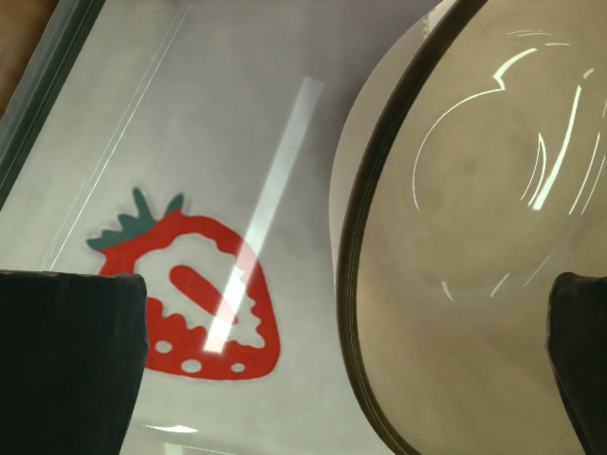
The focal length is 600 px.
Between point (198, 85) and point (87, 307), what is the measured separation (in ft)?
0.287

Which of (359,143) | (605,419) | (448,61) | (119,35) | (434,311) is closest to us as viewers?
(605,419)

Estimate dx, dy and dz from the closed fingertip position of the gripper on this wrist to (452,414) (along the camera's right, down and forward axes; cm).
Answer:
(2.9, 3.9, 5.4)

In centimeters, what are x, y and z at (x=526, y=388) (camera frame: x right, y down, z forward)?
(6.0, 4.3, 16.3)

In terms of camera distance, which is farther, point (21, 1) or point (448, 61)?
point (448, 61)

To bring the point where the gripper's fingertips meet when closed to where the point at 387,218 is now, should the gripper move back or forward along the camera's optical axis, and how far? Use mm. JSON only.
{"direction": "forward", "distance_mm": 71}

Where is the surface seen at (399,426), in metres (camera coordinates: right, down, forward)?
(0.020, 0.040, 0.123)

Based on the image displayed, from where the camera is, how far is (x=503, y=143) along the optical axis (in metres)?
0.171

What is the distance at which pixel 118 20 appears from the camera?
12.6 centimetres

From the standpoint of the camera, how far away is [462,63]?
0.154 m

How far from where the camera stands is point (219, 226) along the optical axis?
0.161m

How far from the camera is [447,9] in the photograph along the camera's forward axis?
9.5cm

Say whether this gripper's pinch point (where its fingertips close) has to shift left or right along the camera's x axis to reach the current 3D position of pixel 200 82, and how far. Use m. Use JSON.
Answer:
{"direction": "left", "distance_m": 0.032}

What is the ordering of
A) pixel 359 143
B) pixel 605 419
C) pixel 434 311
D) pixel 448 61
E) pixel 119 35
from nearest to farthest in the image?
pixel 605 419, pixel 359 143, pixel 119 35, pixel 448 61, pixel 434 311

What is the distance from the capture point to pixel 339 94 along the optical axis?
0.160 metres

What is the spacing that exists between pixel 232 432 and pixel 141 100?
0.105 m

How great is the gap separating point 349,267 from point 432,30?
39 millimetres

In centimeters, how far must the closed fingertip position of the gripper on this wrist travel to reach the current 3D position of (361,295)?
5.0

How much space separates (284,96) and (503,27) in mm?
58

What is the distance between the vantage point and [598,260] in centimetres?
18.0

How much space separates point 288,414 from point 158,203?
83 mm

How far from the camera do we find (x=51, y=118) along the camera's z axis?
0.411ft

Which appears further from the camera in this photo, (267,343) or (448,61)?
(267,343)

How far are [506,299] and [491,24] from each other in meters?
0.080

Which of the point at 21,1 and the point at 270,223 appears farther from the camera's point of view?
the point at 270,223

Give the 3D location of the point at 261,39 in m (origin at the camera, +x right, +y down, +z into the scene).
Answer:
(-0.010, -0.046, 0.147)

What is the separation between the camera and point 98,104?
0.440 feet
